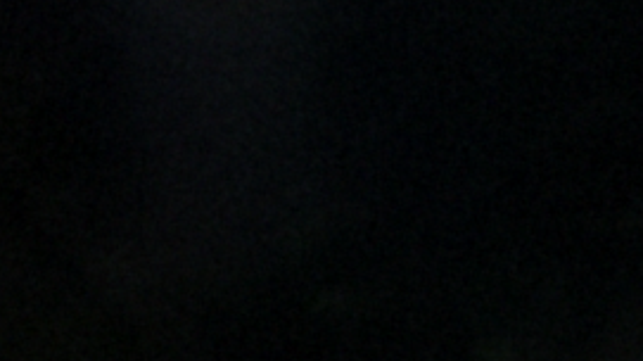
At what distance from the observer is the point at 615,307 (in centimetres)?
9.0

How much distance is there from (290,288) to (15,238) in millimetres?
19

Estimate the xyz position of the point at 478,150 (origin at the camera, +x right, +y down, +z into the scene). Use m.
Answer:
(0.009, -0.002, 0.080)

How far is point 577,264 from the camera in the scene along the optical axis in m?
0.087

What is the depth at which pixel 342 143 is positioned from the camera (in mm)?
82

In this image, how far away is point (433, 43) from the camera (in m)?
0.074

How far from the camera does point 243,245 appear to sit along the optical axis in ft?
0.300

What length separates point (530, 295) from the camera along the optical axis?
0.296ft

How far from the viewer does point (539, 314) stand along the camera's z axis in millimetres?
92

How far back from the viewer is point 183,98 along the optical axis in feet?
0.265

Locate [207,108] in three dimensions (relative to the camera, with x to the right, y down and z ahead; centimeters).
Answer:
(-0.7, -0.4, 8.1)

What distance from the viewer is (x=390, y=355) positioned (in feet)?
0.324

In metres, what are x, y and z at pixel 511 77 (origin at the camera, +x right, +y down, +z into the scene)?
(0.010, -0.006, 0.075)

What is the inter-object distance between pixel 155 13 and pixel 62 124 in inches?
0.49
